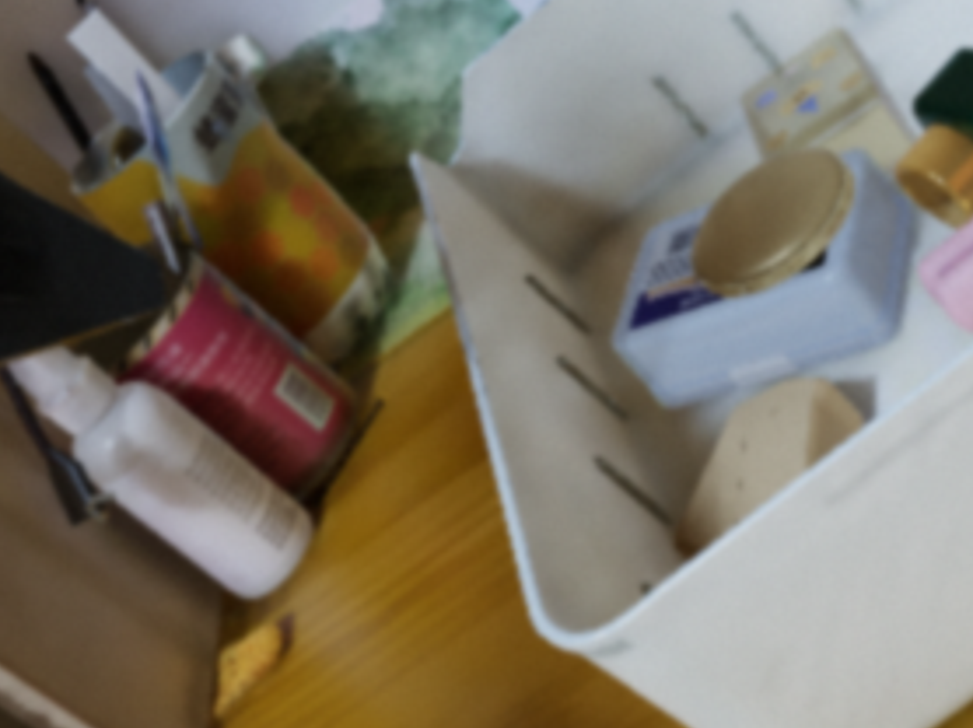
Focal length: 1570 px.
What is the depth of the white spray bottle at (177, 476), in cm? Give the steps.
Physical span ≈ 9.7 cm
Endpoints: (102, 416), (293, 569)
Span in pixels = √((293 - 102)² + (569 - 416)²) = 245 px
Depth = focal length · physical span / span in pixels = 1570 · 9.7 / 245 = 62.2 cm
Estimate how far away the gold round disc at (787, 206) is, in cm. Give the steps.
Physical span ≈ 5.6 cm
Endpoints: (707, 287), (839, 154)
Span in pixels = √((839 - 707)² + (287 - 154)²) = 187 px
Depth = focal length · physical span / span in pixels = 1570 · 5.6 / 187 = 47.0 cm
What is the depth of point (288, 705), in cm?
56.2
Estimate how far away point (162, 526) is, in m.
0.603
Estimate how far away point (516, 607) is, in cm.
51.3
